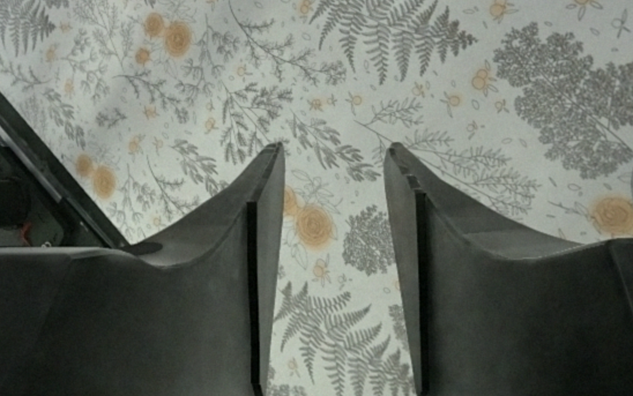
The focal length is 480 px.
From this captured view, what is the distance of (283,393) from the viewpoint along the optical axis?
19.83 inches

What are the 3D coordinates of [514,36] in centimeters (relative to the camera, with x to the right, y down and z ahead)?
(16.0, -13.1, 36.8)

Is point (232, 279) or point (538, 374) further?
point (232, 279)

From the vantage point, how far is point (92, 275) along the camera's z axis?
4.0 cm

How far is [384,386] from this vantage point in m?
0.452

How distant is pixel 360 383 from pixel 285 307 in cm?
10.0

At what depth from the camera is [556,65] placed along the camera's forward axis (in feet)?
1.173

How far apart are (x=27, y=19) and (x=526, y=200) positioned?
66.7cm

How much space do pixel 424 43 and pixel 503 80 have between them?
7.4cm

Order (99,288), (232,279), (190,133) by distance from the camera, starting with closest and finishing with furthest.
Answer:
(99,288), (232,279), (190,133)

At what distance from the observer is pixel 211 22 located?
502 mm

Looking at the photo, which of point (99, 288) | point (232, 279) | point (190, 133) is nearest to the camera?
point (99, 288)

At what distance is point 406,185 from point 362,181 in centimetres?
33.4

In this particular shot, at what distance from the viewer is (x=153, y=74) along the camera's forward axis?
1.794 feet

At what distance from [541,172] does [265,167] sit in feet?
1.029

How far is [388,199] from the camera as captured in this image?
144 mm

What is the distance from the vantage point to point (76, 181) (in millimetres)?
635

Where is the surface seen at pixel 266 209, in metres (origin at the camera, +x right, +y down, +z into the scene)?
(-0.012, 0.002, 0.113)

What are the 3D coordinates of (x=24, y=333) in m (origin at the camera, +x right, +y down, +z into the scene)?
(-0.019, 0.009, 0.033)

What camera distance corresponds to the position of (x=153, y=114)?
55.2cm

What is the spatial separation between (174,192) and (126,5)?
0.766ft
